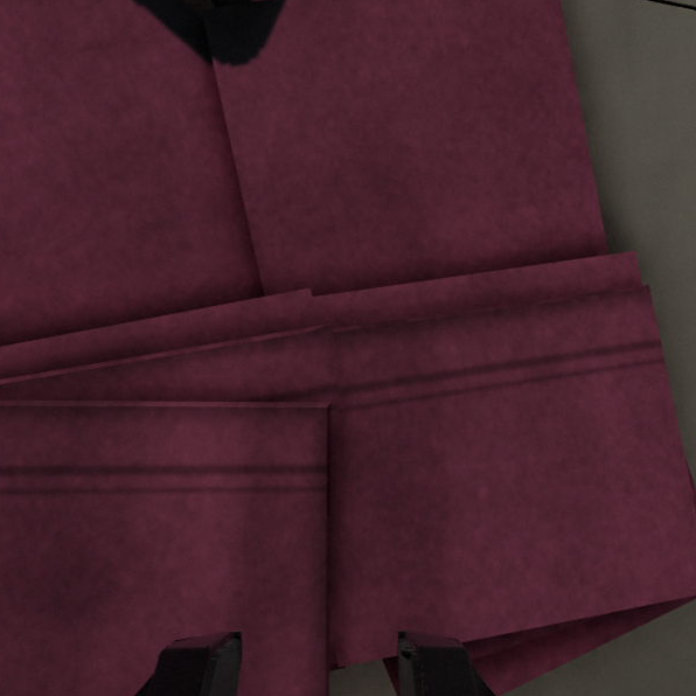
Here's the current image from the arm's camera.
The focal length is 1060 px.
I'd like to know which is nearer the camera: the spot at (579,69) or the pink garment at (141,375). That's the pink garment at (141,375).
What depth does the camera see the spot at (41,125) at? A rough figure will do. It's 25cm away.
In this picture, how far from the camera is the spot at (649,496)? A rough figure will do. Its depth is about 25cm.
